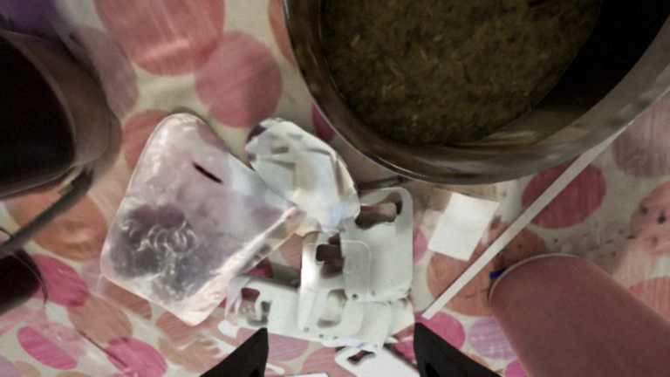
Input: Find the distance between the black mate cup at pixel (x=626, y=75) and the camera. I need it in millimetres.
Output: Approx. 51 mm.
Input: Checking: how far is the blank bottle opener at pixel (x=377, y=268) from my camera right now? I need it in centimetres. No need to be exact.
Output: Approx. 17 cm.
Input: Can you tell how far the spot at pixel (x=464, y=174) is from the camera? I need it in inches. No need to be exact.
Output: Approx. 2 in.
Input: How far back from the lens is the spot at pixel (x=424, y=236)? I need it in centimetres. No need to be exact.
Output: Approx. 17 cm.
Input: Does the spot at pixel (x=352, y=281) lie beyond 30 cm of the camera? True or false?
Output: False.
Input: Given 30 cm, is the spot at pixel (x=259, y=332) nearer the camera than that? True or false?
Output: True.
